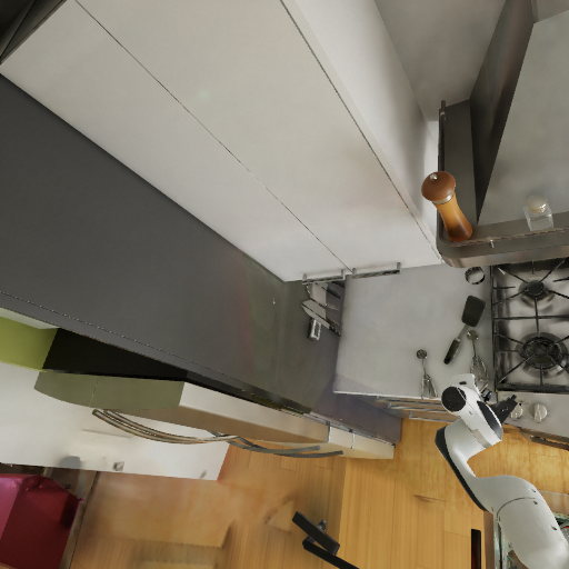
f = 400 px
[request] Straight-line distance, the cabinet door located at x=236, y=89 to the glass shaker located at x=537, y=203?
[reply] roughly 61.1 centimeters
[request] Which is the closer of the two, pixel x=331, y=552 or the cabinet door located at x=236, y=89?
[reply] the cabinet door located at x=236, y=89
[request] how far away is pixel x=468, y=376 from the camera in this shot
[reply] roughly 124.9 centimeters
[request] Can you tell if pixel x=491, y=453 is more than 300 centimeters away from the camera? Return a boolean.
[reply] false
[request] is the pepper mill located at x=435, y=188 nearer to camera compared to pixel x=393, y=340
Return a boolean.
[reply] true
[request] Can you estimate how far the pepper mill located at x=435, y=188 is from pixel x=393, y=340?
[reply] roughly 111.1 centimeters
